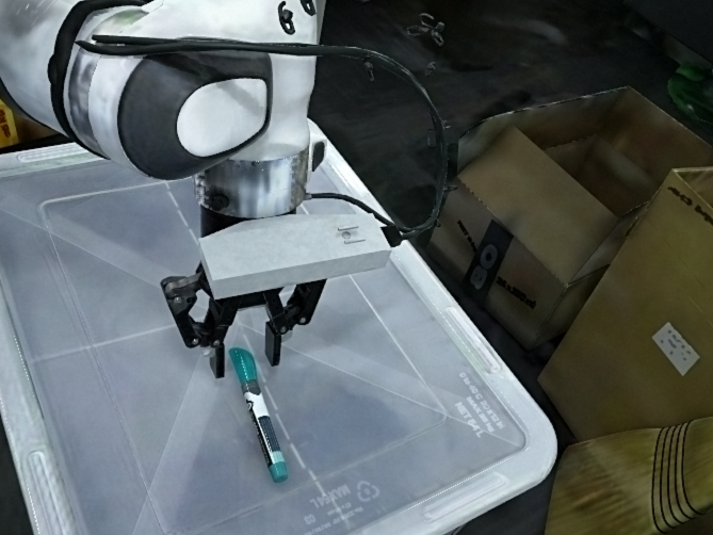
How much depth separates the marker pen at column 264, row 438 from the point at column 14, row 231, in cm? Estimated 11.3 centimeters.
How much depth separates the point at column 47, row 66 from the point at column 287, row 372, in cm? Estimated 27.3 centimeters.
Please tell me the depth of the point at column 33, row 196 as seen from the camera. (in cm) Estimated at 76.4 centimeters.
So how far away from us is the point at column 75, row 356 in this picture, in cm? The depth is 64.3 centimeters.
